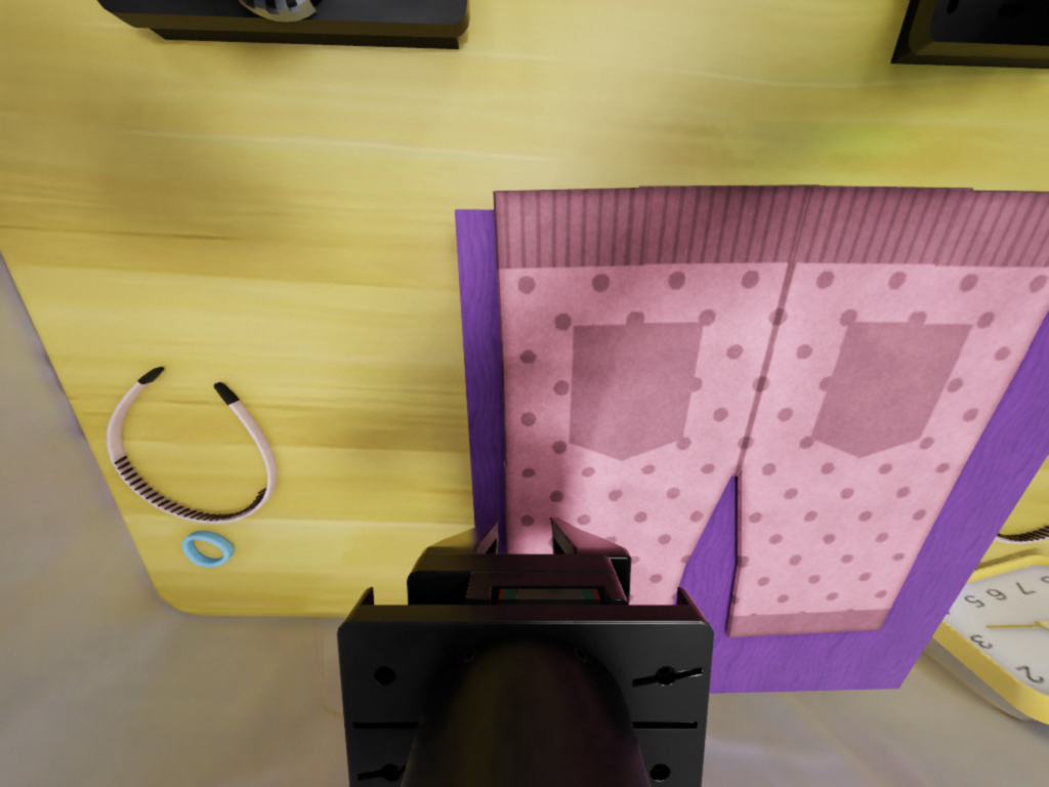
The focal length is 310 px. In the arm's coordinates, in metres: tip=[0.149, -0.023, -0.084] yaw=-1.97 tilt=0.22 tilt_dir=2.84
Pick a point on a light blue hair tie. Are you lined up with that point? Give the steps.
Light blue hair tie: pixel (201, 561)
Spot straight below the gripper: (524, 514)
Offset right in the picture: about -0.330 m
Offset up in the picture: about -0.131 m
Picture right, in the arm's axes = (cos(yaw), sin(yaw)) = (cos(-1.97), sin(-1.97)) = (-0.389, -0.921)
Picture up, in the arm's axes = (-sin(yaw), cos(yaw)) = (0.921, -0.389)
Move = offset right * picture right + offset up * picture up = -0.330 * (-0.389, -0.921) + (-0.131) * (0.921, -0.389) = (0.008, 0.355) m
Goal = tip + move = (0.149, -0.023) + (0.008, 0.355) = (0.157, 0.332) m
Distance to move = sqrt(0.008^2 + 0.355^2) = 0.355 m
Lined up (within 0.02 m)? 0.355 >= 0.02, so no
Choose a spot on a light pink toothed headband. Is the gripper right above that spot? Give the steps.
Light pink toothed headband: pixel (117, 459)
Spot straight below the gripper: (524, 514)
Offset right in the picture: about -0.361 m
Offset up in the picture: about -0.010 m, ignoring height (the point only appears above the landing spot because of the viewpoint)
Picture right, in the arm's axes = (cos(yaw), sin(yaw)) = (cos(-1.97), sin(-1.97)) = (-0.389, -0.921)
Picture up, in the arm's axes = (-sin(yaw), cos(yaw)) = (0.921, -0.389)
Move = offset right * picture right + offset up * picture up = -0.361 * (-0.389, -0.921) + (-0.010) * (0.921, -0.389) = (0.131, 0.336) m
Goal = tip + move = (0.149, -0.023) + (0.131, 0.336) = (0.280, 0.313) m
Distance to move = sqrt(0.131^2 + 0.336^2) = 0.361 m
Lined up (within 0.02 m)? 0.361 >= 0.02, so no
